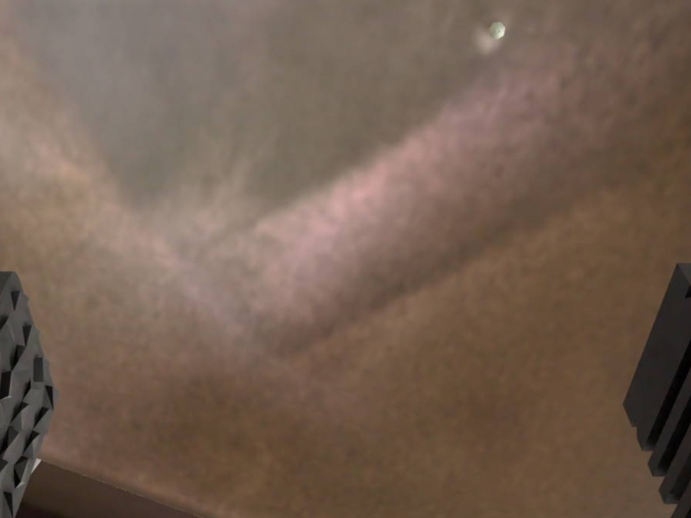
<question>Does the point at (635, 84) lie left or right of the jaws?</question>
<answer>right</answer>
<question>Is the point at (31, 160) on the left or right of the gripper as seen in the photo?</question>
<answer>left</answer>
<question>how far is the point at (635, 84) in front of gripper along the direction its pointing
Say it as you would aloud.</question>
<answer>four inches</answer>
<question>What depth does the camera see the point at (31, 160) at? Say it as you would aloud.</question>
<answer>eight inches</answer>
